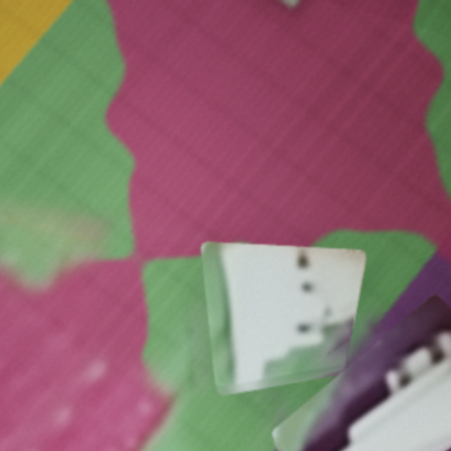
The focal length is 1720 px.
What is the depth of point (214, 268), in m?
0.437
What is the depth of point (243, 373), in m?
0.431
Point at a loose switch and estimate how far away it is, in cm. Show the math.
Pixel: (281, 310)
Edge pixels: (208, 317), (353, 325)
Apparent span = √((353 − 208)² + (325 − 317)²) = 145 px
Real span ≈ 3.7 cm
Distance from the camera = focal length × real span ÷ apparent span = 1720 × 3.7 ÷ 145 = 43.9 cm
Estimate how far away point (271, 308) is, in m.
0.434
